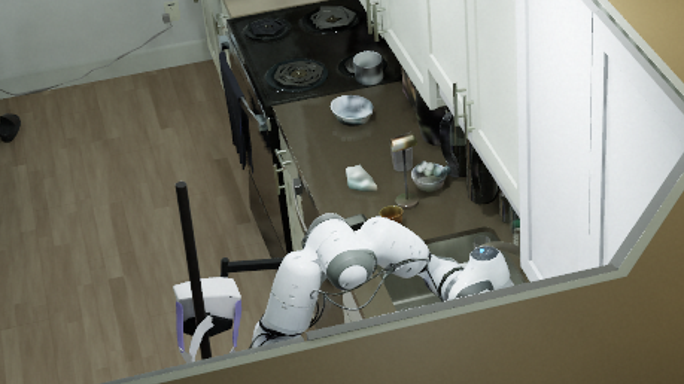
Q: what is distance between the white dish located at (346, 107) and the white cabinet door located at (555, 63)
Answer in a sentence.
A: I'd say 2.19 m.
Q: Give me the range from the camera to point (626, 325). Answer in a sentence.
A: The camera is 2.00 m from point (626, 325).
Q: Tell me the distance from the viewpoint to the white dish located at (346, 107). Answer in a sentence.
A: It's about 5.24 m away.
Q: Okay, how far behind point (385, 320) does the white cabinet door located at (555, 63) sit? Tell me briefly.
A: Estimated 1.04 m.
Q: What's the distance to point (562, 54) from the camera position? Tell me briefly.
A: Close to 3.04 m.
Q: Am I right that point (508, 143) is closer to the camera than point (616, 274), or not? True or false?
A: False
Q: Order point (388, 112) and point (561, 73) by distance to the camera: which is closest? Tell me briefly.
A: Point (561, 73), by the look of it.
